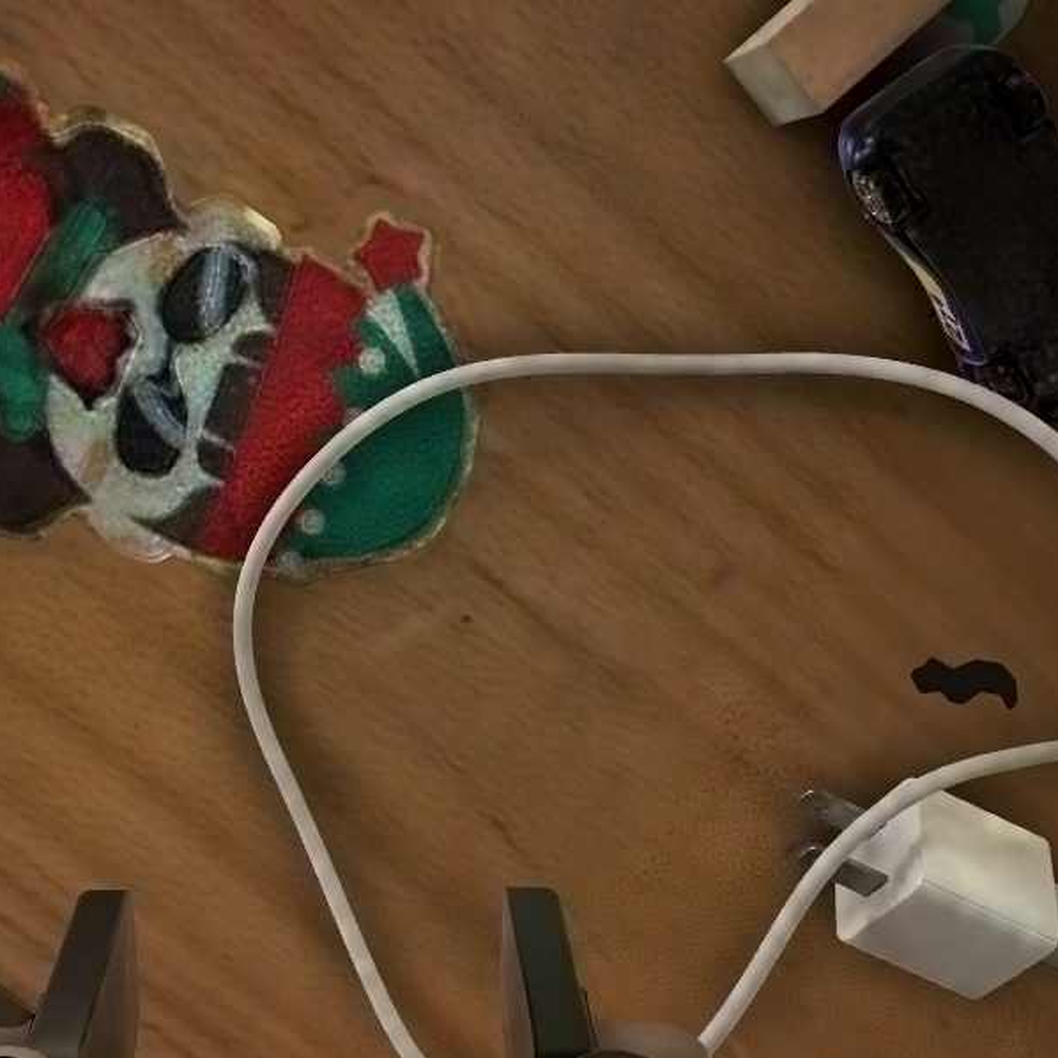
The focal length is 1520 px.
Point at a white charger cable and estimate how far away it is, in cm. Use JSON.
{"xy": [759, 363], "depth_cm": 27.3}
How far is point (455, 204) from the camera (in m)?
0.270
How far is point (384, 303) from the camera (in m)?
0.273
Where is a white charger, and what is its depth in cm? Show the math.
Location: (981, 912)
Edges: (950, 988), (1023, 828)
Span in pixels = √((1023 − 950)² + (988 − 828)²) = 176 px
Actual span ≈ 3.2 cm
Distance = focal length × actual span ÷ span in pixels = 1520 × 3.2 ÷ 176 = 27.6 cm
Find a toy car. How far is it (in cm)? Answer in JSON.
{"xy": [981, 222], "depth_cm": 25.0}
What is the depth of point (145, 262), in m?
0.270
